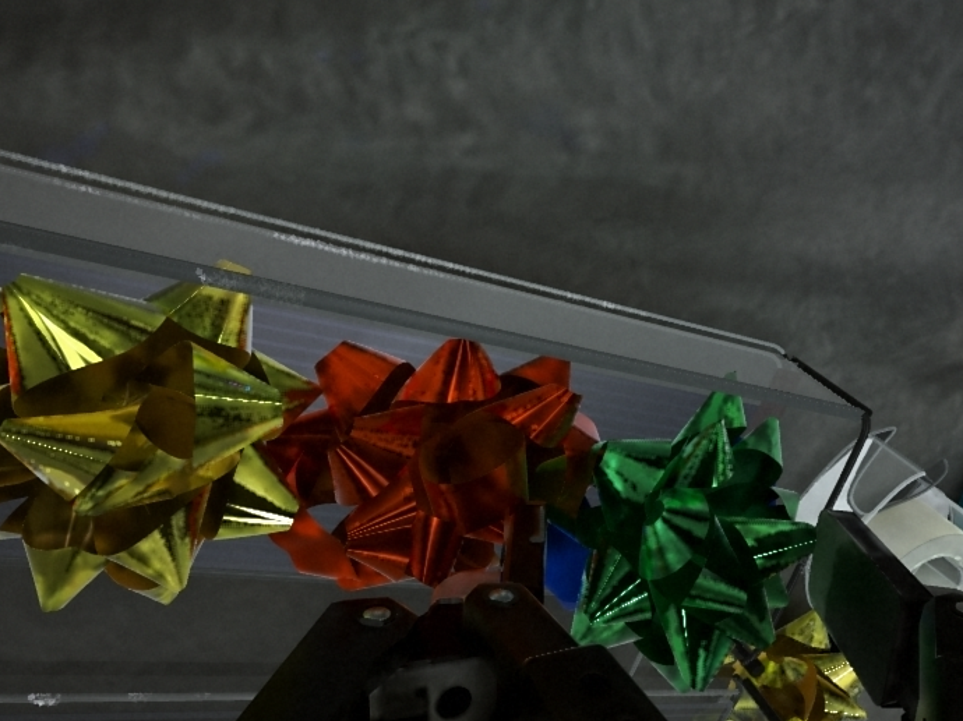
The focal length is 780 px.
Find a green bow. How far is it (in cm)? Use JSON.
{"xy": [659, 585], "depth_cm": 17.6}
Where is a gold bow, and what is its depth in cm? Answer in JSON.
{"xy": [144, 414], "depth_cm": 14.3}
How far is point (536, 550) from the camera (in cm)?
14.3
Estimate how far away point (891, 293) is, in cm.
20.6
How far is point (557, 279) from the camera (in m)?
0.176
